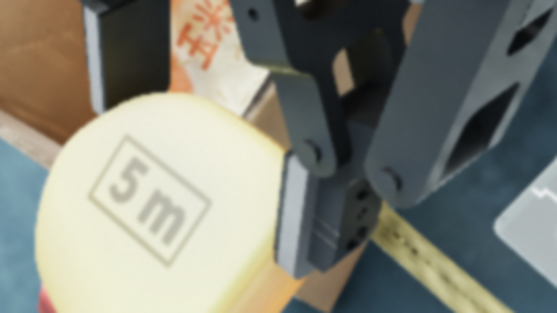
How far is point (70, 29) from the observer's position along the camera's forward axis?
1.312ft

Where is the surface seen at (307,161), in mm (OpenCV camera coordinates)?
(5, 1, 183)

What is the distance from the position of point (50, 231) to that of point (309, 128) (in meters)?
0.085

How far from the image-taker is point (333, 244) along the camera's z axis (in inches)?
7.94

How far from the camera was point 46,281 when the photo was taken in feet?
0.747

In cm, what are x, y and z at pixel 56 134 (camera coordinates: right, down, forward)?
(-10.1, -1.0, 41.9)

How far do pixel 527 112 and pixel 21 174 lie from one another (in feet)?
0.872

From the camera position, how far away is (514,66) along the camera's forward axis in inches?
6.13

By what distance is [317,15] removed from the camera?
0.566 ft

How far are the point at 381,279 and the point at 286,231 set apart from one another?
0.747 feet

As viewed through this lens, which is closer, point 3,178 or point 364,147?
point 364,147

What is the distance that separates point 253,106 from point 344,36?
0.119 metres

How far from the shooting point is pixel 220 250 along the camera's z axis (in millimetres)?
214

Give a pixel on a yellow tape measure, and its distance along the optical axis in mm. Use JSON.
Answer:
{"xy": [142, 274], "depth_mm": 218}

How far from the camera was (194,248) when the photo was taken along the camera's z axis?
21.6 cm

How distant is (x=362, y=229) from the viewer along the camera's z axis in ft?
0.688
